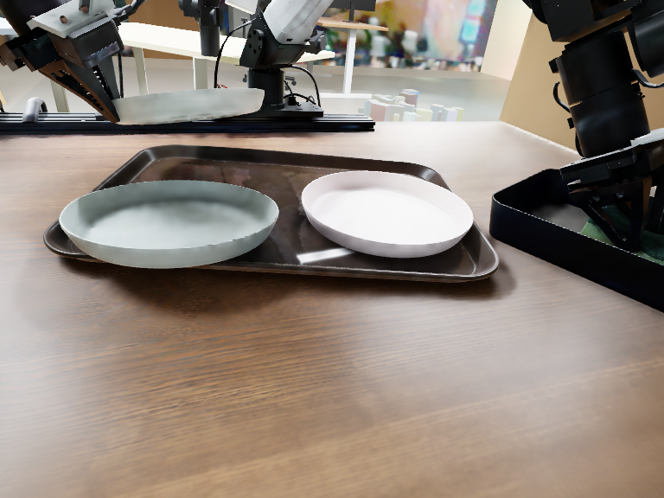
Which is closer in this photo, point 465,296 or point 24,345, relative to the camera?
point 24,345

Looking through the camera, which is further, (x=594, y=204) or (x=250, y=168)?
(x=250, y=168)

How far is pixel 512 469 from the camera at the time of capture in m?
0.227

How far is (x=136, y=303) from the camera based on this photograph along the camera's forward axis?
316mm

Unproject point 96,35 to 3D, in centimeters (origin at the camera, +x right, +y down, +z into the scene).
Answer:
(-19.0, -17.2, 33.8)

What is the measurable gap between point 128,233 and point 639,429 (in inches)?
16.00

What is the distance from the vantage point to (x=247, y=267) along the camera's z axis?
0.344 m

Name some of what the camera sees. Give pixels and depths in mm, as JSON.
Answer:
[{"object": "white plate", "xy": [430, 223], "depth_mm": 462}, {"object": "grey-green plate", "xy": [143, 236], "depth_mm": 369}]

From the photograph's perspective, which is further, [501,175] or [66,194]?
[501,175]

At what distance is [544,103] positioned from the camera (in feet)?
2.806

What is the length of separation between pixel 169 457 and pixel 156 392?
0.046 meters

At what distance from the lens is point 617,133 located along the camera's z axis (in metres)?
0.390

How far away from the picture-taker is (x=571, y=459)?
23.5cm

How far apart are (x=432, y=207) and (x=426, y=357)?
24.6 centimetres

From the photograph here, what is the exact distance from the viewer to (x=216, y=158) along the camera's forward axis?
1.926 ft

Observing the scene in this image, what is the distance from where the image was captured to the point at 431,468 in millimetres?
223

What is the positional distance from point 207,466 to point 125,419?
0.185 ft

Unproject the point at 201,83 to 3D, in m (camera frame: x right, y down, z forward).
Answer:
(-0.524, -0.667, 1.690)
